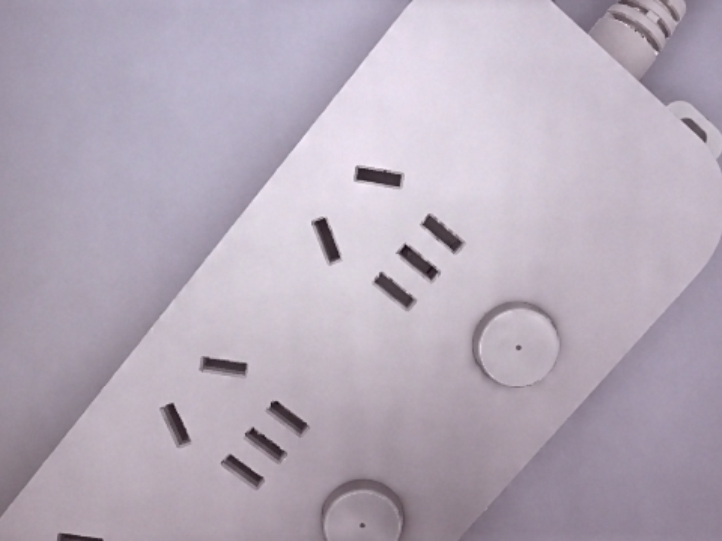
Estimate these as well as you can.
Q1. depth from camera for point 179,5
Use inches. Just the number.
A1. 5.1

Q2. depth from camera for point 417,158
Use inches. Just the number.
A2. 4.1

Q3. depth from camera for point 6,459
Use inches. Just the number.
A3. 5.8

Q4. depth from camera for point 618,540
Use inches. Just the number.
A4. 5.8

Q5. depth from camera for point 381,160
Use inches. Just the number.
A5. 4.1

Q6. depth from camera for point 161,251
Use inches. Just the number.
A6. 5.5

